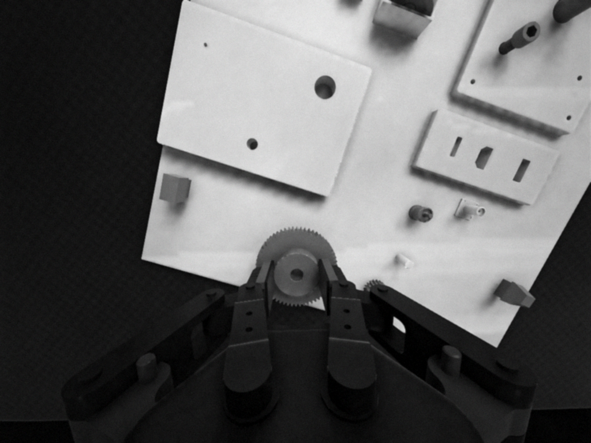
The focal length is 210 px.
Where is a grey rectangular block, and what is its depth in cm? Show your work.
Position in the image: (170, 190)
Edges: (172, 203), (177, 174)
Size in the image = √((177 - 172)² + (203 - 174)²) = 29 px
Real size ≈ 2.5 cm
Distance = focal length · real size / size in the image = 210 · 2.5 / 29 = 18.1 cm
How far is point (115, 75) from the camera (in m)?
0.18
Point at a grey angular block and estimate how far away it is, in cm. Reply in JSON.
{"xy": [514, 292], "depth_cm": 19.8}
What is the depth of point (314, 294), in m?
0.16
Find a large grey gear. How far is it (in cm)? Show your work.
Position in the image: (303, 248)
Edges: (279, 231), (316, 298)
Size in the image = √((316 - 279)² + (298 - 231)²) = 77 px
Real size ≈ 6.0 cm
Distance = focal length · real size / size in the image = 210 · 6.0 / 77 = 16.4 cm
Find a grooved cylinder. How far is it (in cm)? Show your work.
Position in the image: (418, 215)
Edges: (409, 210), (432, 216)
Size in the image = √((432 - 409)² + (216 - 210)²) = 24 px
Real size ≈ 2.2 cm
Distance = focal length · real size / size in the image = 210 · 2.2 / 24 = 19.3 cm
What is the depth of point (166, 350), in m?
0.08
